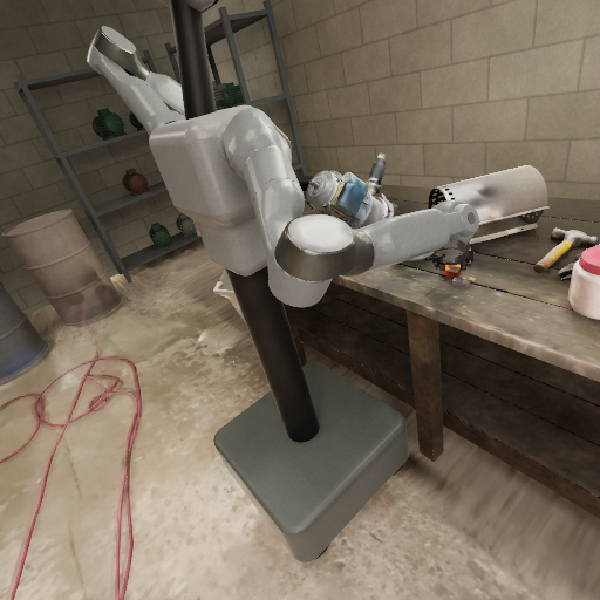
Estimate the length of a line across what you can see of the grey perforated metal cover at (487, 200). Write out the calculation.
True span ≈ 18.9 cm
Endpoints: (481, 175), (497, 237)
Span in pixels = √((497 - 481)² + (237 - 175)²) = 64 px
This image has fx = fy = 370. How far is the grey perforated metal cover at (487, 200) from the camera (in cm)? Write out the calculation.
Depth = focal length × true span / span in pixels = 370 × 18.9 / 64 = 109.3 cm
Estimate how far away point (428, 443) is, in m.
1.433
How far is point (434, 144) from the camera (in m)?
2.253
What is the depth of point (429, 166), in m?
2.352
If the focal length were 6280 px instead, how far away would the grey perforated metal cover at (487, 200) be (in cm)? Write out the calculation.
Depth = focal length × true span / span in pixels = 6280 × 18.9 / 64 = 1854.6 cm
